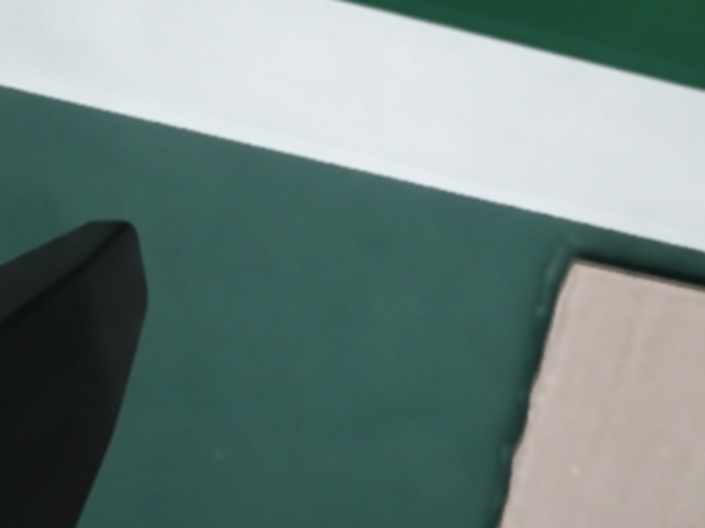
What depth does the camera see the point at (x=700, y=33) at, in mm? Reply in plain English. 209mm or so.
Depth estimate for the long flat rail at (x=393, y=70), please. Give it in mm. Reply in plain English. Roughly 220mm.
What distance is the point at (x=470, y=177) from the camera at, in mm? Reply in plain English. The point at (x=470, y=177) sits about 229mm away.
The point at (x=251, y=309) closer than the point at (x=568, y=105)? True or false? False.
